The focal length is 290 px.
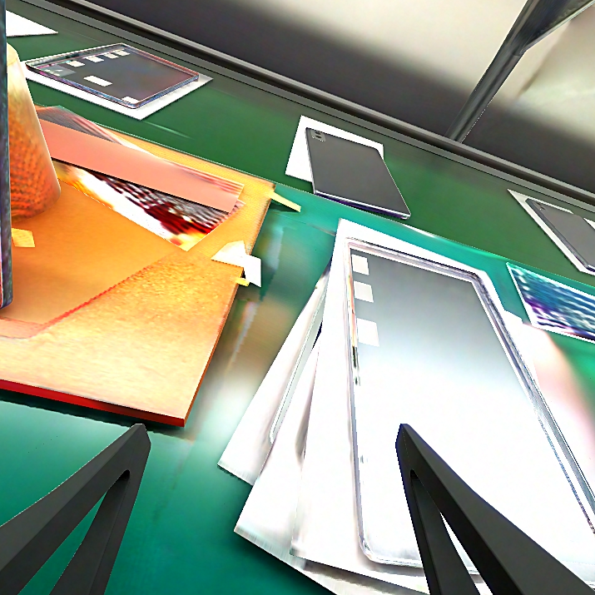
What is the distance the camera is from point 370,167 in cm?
55.1

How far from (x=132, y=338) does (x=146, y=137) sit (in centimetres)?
35.7

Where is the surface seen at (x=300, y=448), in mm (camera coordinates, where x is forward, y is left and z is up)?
(179, -2, -91)

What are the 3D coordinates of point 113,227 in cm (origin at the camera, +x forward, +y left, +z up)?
(23.8, 15.3, 5.9)

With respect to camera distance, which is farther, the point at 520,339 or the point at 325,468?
the point at 520,339

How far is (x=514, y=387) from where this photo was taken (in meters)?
0.248

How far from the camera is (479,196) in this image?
2.153 ft

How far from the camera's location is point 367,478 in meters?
0.167

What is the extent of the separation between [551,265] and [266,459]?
0.617 m

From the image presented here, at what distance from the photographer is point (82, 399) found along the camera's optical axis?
16.1 cm

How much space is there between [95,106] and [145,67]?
0.217 meters

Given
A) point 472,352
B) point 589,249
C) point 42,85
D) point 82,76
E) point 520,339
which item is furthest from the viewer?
point 589,249

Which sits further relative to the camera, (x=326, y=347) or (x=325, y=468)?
(x=326, y=347)

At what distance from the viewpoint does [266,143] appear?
51.1 cm

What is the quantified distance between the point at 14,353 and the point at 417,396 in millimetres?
254

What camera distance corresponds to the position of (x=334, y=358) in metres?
0.217

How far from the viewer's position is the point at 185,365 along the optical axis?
18.5cm
